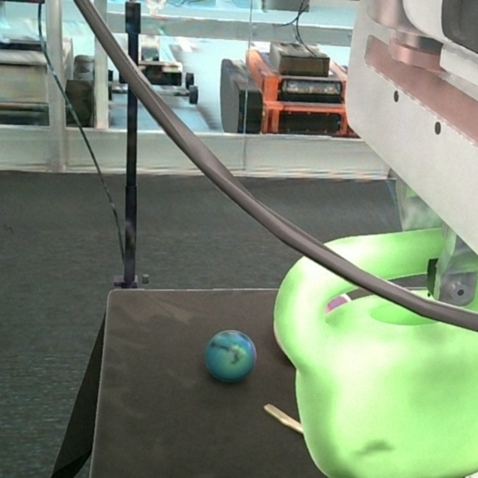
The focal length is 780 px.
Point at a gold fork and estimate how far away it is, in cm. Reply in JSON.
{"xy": [269, 407], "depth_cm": 92.5}
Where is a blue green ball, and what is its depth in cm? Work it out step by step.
Location: (229, 366)
Endpoints: (204, 356), (256, 356)
Size in the image = 256 - 204 = 52 px
Actual size ≈ 6.2 cm
Depth = focal length · actual size / size in the image = 780 · 6.2 / 52 = 93.0 cm
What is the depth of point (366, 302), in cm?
37.4
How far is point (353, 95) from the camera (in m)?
0.403
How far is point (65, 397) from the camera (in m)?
1.828
